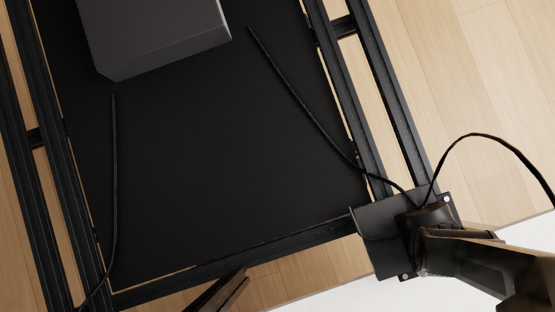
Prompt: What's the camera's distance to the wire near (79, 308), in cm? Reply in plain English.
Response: I'd say 70.3 cm.

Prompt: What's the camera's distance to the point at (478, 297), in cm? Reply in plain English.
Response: I'd say 71.2 cm.

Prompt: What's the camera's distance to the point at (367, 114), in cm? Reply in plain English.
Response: I'd say 150.5 cm.

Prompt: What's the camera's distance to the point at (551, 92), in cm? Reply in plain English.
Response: I'd say 145.7 cm.

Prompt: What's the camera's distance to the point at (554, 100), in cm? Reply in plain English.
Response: I'd say 145.3 cm.

